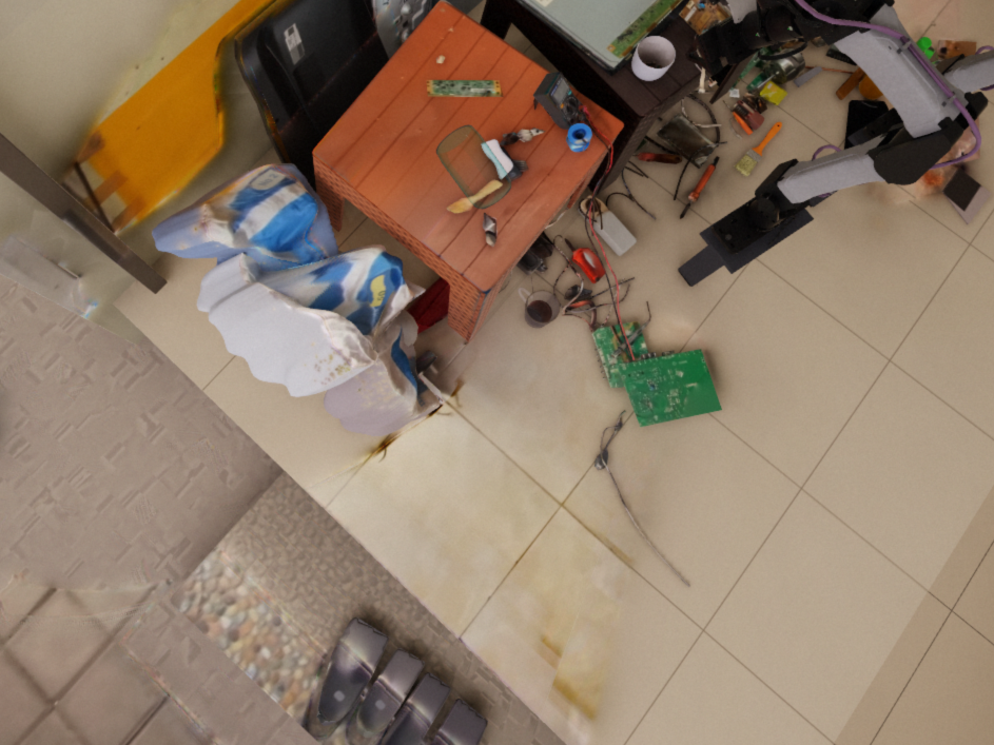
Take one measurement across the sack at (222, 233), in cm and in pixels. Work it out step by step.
Physical size ≈ 34.7 cm
Edge pixels: (162, 251), (324, 203)
Apparent size = √((324 − 162)² + (251 − 203)²) = 169 px
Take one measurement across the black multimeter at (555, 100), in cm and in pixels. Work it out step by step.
Physical size ≈ 11.0 cm
Edge pixels: (541, 81), (573, 125)
Apparent size = √((573 − 541)² + (125 − 81)²) = 54 px
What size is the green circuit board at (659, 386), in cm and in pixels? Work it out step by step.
Physical size ≈ 20.5 cm
Edge pixels: (627, 393), (710, 376)
Apparent size = √((710 − 627)² + (393 − 376)²) = 85 px
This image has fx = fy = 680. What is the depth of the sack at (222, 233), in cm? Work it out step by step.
Depth = focal length × physical size ÷ apparent size = 680 × 34.7 ÷ 169 = 139.6 cm
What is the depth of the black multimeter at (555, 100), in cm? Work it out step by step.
Depth = focal length × physical size ÷ apparent size = 680 × 11.0 ÷ 54 = 138.5 cm
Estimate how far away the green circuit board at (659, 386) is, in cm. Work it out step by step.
Depth = focal length × physical size ÷ apparent size = 680 × 20.5 ÷ 85 = 164.0 cm
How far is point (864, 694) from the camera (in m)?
1.479
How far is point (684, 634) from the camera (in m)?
1.501
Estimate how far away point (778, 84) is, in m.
1.849
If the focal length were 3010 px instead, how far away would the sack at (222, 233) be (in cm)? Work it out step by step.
Depth = focal length × physical size ÷ apparent size = 3010 × 34.7 ÷ 169 = 618.0 cm
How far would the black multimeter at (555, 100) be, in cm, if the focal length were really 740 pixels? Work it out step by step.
Depth = focal length × physical size ÷ apparent size = 740 × 11.0 ÷ 54 = 150.7 cm
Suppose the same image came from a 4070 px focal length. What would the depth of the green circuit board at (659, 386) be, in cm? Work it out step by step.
Depth = focal length × physical size ÷ apparent size = 4070 × 20.5 ÷ 85 = 981.6 cm
